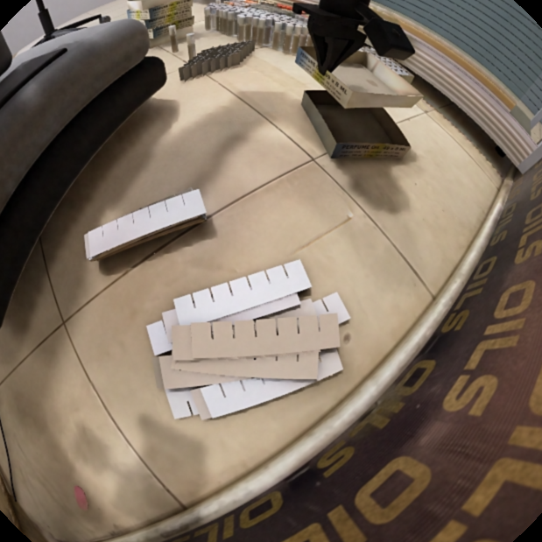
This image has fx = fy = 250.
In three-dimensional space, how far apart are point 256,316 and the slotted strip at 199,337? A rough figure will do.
approximately 6 centimetres

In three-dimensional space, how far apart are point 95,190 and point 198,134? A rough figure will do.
approximately 18 centimetres

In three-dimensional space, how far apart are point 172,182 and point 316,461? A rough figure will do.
approximately 37 centimetres

